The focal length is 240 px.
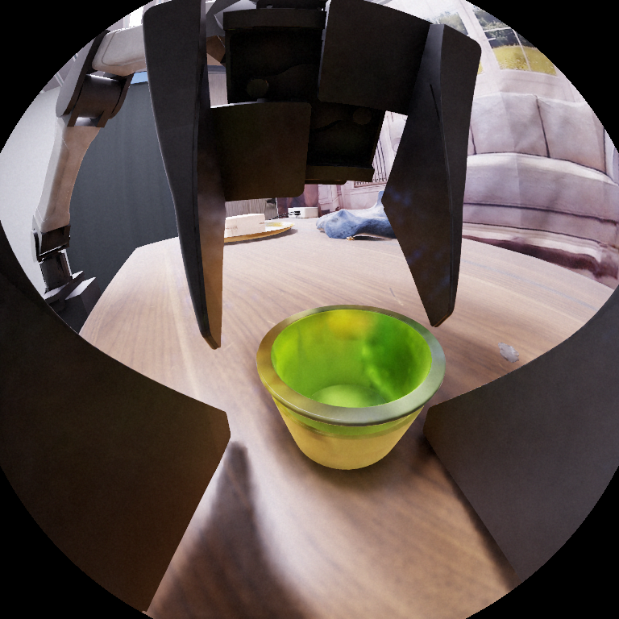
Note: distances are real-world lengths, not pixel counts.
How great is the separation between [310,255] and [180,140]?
0.954 ft

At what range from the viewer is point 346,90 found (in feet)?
0.220

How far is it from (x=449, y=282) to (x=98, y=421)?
9.3cm

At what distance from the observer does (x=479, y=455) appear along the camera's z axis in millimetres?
43

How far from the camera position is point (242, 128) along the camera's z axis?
0.253 feet

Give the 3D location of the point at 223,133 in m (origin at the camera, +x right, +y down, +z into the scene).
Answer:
(-0.036, -0.074, 0.077)

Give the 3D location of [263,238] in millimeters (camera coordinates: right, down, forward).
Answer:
(-99, -154, 500)

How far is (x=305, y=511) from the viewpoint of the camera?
5.4 cm

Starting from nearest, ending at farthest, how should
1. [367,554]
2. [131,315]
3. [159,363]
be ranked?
[367,554] → [159,363] → [131,315]

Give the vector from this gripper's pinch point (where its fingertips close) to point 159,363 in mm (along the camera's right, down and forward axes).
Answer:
(-98, -9, 46)

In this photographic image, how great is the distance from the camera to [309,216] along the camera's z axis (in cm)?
93.6

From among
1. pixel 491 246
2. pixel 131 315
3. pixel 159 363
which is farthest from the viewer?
pixel 491 246

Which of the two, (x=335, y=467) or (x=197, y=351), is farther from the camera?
(x=197, y=351)

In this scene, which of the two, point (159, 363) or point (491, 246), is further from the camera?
point (491, 246)

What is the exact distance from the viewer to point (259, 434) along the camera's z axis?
0.082 meters

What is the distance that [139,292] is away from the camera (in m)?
0.240

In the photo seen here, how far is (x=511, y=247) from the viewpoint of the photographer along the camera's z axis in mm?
402

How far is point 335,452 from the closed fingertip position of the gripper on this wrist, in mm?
19

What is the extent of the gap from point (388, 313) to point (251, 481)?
77mm

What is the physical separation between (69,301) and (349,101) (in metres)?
0.484

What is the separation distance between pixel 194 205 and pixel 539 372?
0.088 meters

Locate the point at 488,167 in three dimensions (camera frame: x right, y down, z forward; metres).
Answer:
(0.404, -0.322, 0.365)

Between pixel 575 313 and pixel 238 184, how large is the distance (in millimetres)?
326

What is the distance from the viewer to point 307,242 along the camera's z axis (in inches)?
16.92

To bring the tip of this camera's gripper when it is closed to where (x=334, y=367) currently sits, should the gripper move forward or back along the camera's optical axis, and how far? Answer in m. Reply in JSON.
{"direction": "forward", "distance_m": 0.021}

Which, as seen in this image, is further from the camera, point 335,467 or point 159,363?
point 159,363

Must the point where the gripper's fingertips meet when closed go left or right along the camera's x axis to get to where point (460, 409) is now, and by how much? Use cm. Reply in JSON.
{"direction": "right", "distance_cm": 3.7}
